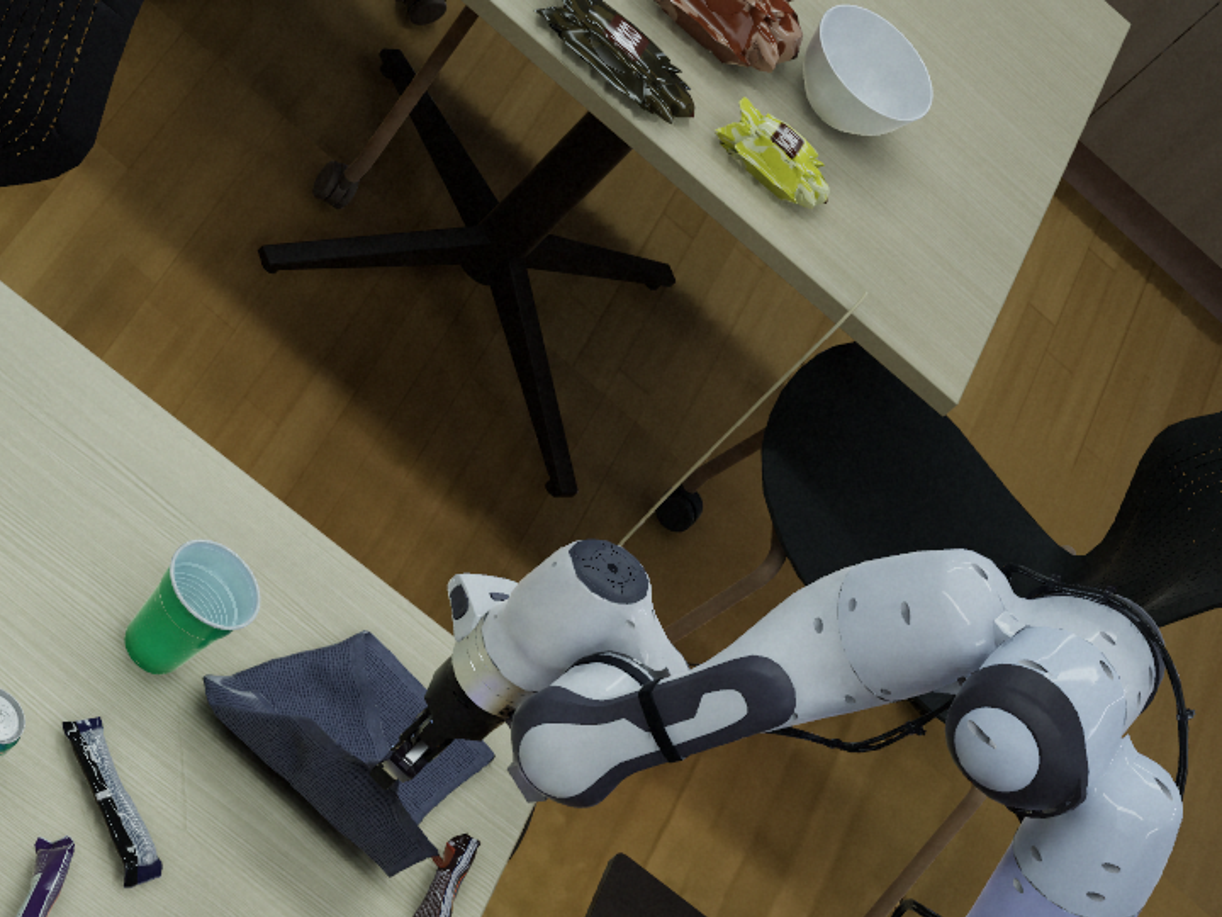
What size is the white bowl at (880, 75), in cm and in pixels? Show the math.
Actual size ≈ 16.8 cm
Opposite edges: (808, 47), (929, 108)
Apparent size = √((929 - 808)² + (108 - 47)²) = 136 px
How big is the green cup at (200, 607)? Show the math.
Actual size ≈ 13.2 cm
Opposite edges: (158, 673), (235, 553)
Apparent size = √((235 - 158)² + (673 - 553)²) = 143 px
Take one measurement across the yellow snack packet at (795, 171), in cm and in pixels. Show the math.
Actual size ≈ 14.3 cm
Opposite edges: (739, 122), (828, 201)
Apparent size = √((828 - 739)² + (201 - 122)²) = 119 px
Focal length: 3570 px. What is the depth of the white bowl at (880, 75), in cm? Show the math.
Distance = focal length · actual size / apparent size = 3570 · 16.8 / 136 = 441.0 cm
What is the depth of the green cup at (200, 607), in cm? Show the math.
Distance = focal length · actual size / apparent size = 3570 · 13.2 / 143 = 329.5 cm
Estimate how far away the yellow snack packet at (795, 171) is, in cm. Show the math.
Distance = focal length · actual size / apparent size = 3570 · 14.3 / 119 = 429.0 cm
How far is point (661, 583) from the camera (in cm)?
477.9
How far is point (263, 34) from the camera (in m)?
4.884
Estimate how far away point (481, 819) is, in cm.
336.2
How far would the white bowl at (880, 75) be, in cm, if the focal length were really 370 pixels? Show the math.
Distance = focal length · actual size / apparent size = 370 · 16.8 / 136 = 45.7 cm
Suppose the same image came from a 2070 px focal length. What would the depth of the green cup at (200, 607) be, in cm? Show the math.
Distance = focal length · actual size / apparent size = 2070 · 13.2 / 143 = 191.1 cm
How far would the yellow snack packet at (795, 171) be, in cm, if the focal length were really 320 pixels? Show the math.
Distance = focal length · actual size / apparent size = 320 · 14.3 / 119 = 38.5 cm
